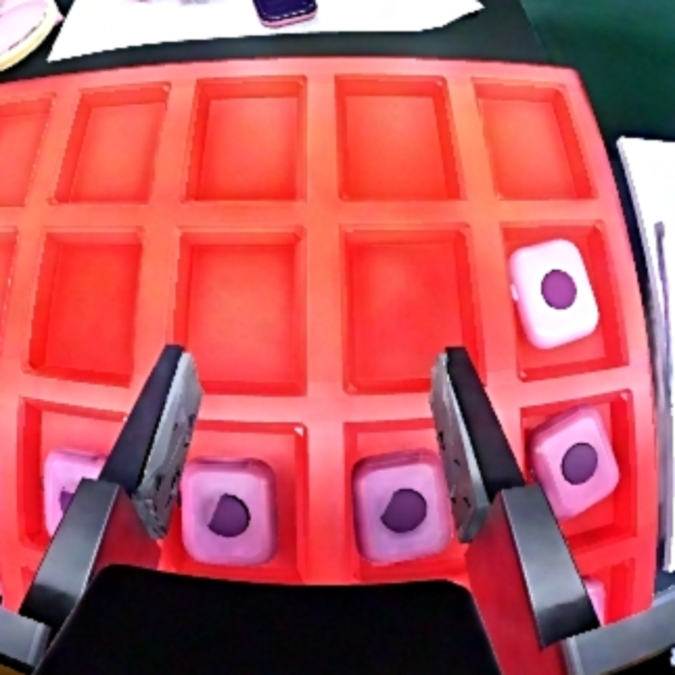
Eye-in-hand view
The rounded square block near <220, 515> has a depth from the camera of 17.2cm.
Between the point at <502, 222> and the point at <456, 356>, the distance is 11.6cm.
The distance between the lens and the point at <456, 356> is 9.8cm.
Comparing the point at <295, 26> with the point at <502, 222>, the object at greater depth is the point at <295, 26>.
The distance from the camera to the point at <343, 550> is 17.1cm.
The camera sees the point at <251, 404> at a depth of 17.7cm.
